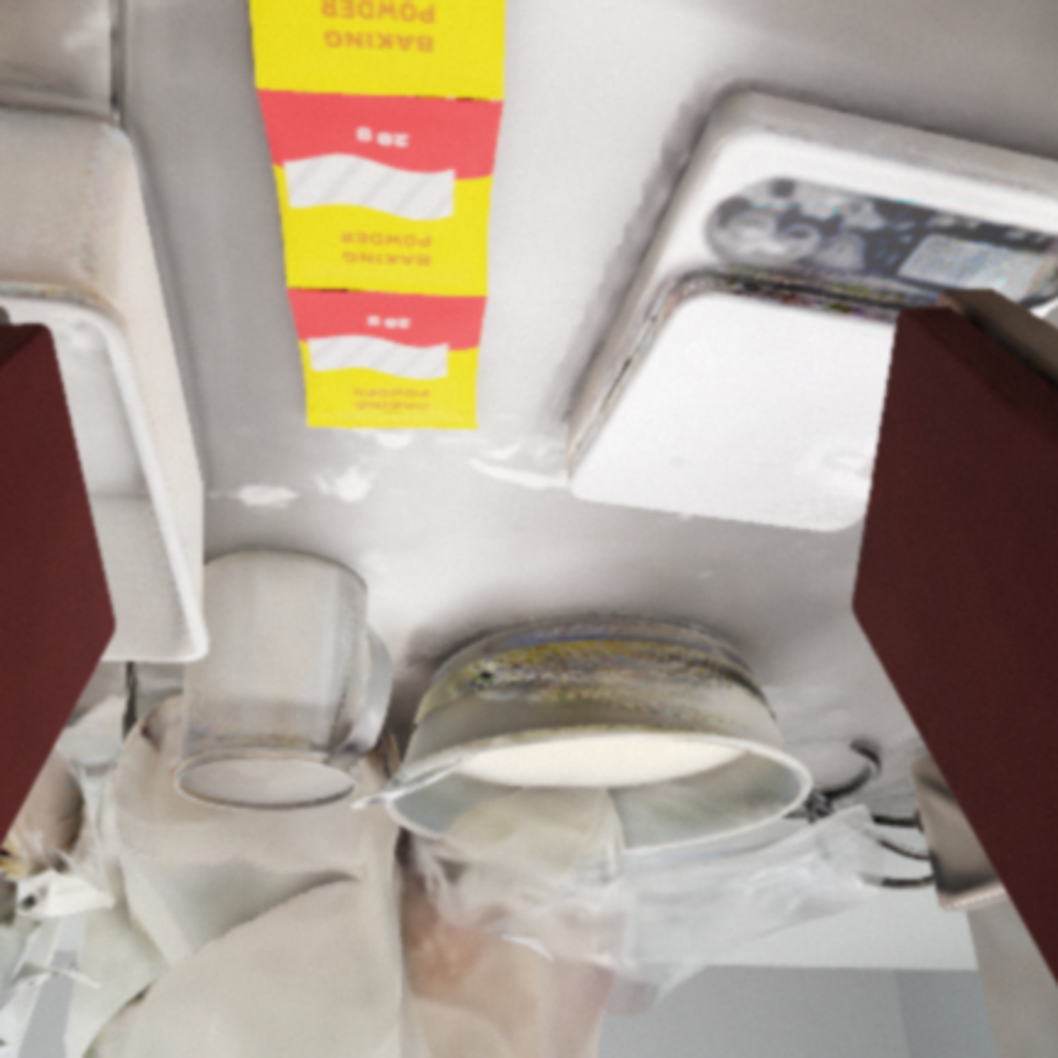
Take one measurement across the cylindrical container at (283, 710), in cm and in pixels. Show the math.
Actual size ≈ 13.2 cm
Opposite edges: (271, 810), (304, 551)
Size in the image = sqrt((304 - 271)^2 + (810 - 551)^2) = 261 px
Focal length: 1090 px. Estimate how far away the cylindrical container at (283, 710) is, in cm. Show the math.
Distance from the camera = focal length * actual size / size in the image = 1090 * 13.2 / 261 = 55.1 cm
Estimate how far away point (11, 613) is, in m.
0.062
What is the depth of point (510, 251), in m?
0.352
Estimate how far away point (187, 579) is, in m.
0.381
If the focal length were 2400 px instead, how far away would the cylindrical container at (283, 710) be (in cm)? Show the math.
Distance from the camera = focal length * actual size / size in the image = 2400 * 13.2 / 261 = 121.4 cm
